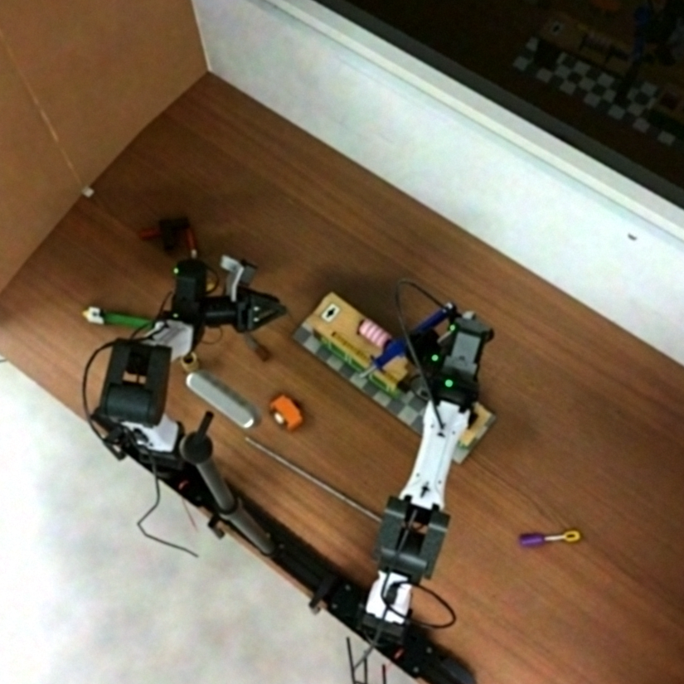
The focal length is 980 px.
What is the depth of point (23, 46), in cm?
173.4
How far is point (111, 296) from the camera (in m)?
2.072
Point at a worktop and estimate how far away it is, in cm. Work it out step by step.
Position in the image: (349, 329)
Opposite edges: (339, 347), (363, 315)
Size in pixels = sqrt((363 - 339)^2 + (347 - 315)^2) = 40 px
True size: about 8.0 cm
Depth = focal length * true size / size in pixels = 980 * 8.0 / 40 = 196.0 cm
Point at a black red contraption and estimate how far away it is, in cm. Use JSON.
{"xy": [166, 238], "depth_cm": 207.6}
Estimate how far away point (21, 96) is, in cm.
180.5
